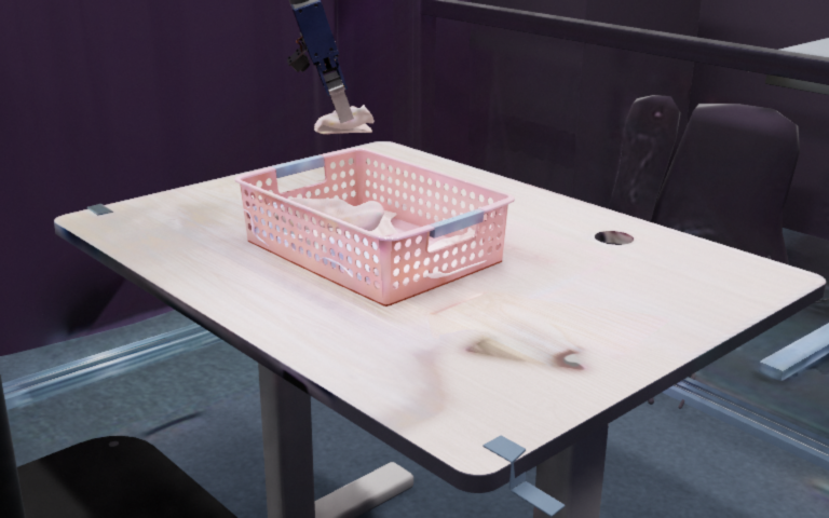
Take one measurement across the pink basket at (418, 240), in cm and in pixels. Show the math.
True size: about 32.5 cm
Edge pixels: (239, 184), (494, 264)
Apparent size = sqrt((494 - 239)^2 + (264 - 184)^2) = 267 px
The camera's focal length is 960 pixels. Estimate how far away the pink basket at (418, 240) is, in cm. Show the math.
Depth = focal length * true size / apparent size = 960 * 32.5 / 267 = 116.9 cm
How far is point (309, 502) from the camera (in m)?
1.60
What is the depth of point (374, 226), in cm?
116.1
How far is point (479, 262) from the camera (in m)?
1.13
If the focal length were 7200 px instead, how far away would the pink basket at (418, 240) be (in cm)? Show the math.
Depth = focal length * true size / apparent size = 7200 * 32.5 / 267 = 876.4 cm
